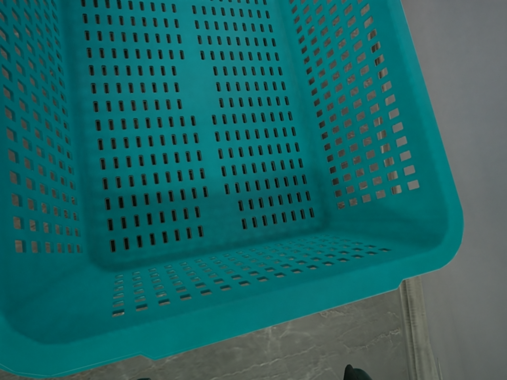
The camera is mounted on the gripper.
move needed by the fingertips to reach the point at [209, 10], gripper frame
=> 0.03 metres left; 0.12 metres up; 0.29 metres forward
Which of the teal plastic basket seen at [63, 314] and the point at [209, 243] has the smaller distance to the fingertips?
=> the teal plastic basket seen at [63, 314]
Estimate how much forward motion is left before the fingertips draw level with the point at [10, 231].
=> about 0.07 metres
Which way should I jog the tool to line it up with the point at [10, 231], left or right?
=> left
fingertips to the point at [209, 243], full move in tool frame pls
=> 0.03 metres left; 0.05 metres down; 0.16 metres forward
